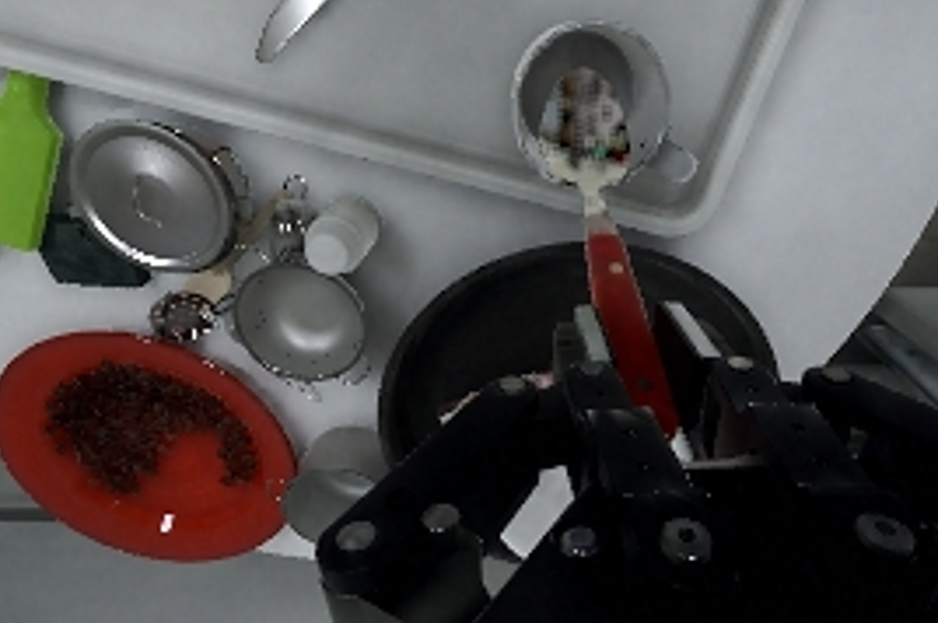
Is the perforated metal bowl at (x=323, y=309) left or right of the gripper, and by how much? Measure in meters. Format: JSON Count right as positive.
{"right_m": -0.176}
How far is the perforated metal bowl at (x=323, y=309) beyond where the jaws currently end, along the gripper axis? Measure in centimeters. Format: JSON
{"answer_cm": 26.3}
